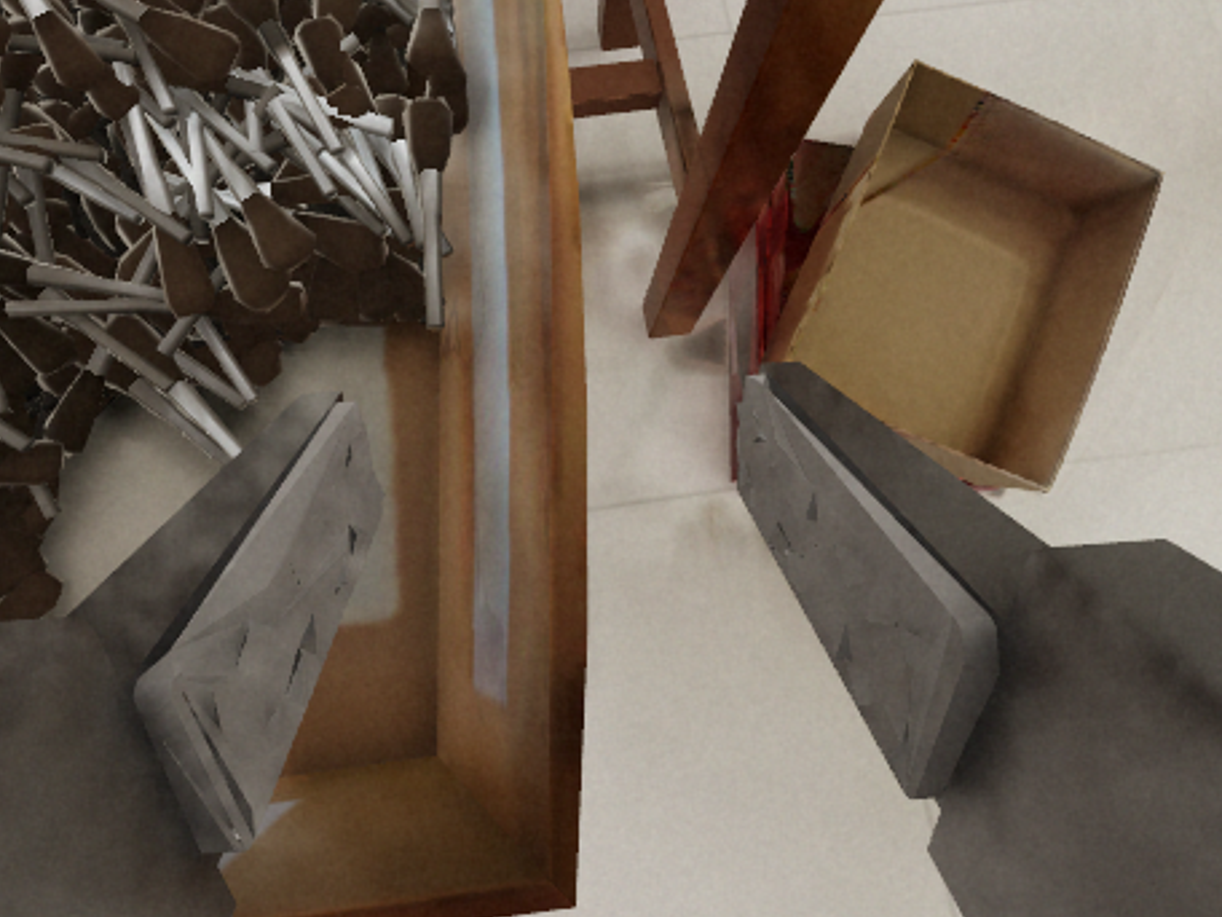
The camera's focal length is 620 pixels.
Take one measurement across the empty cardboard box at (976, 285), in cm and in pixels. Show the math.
True span ≈ 26.5 cm
Edge pixels: (822, 217), (1106, 343)
Apparent span = √((1106 - 822)² + (343 - 217)²) = 311 px
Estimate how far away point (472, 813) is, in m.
0.074
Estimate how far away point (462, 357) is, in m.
0.104
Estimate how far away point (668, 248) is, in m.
0.580
